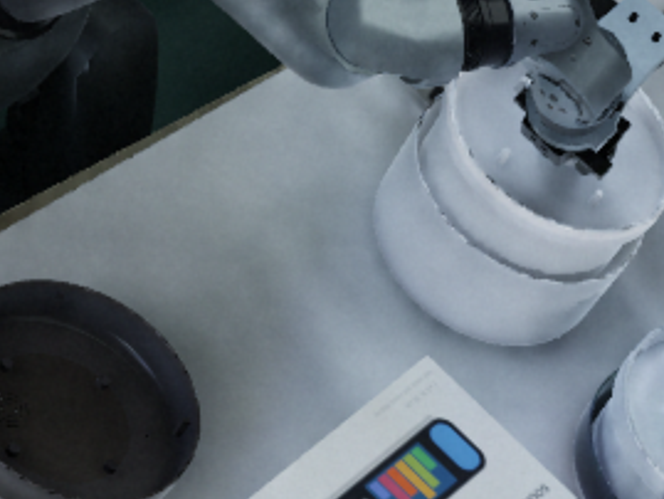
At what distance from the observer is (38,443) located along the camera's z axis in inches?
132.29

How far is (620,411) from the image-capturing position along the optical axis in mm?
3490

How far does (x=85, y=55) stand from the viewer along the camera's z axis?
11.970ft

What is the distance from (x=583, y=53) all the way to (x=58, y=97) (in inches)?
18.85

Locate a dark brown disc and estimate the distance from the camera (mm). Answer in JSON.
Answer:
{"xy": [124, 433], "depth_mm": 3395}

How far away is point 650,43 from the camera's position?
345.3 cm

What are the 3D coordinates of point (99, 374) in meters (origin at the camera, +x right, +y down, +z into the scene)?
(-0.151, 0.081, 3.417)

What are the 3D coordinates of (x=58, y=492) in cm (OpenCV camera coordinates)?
(-17.4, 15.5, 334.2)

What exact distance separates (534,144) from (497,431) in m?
0.200

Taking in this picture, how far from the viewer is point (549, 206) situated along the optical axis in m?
3.513

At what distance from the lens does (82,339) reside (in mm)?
3429

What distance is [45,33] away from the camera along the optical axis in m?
3.552

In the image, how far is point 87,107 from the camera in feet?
12.026

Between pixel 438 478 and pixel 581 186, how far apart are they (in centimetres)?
28.0
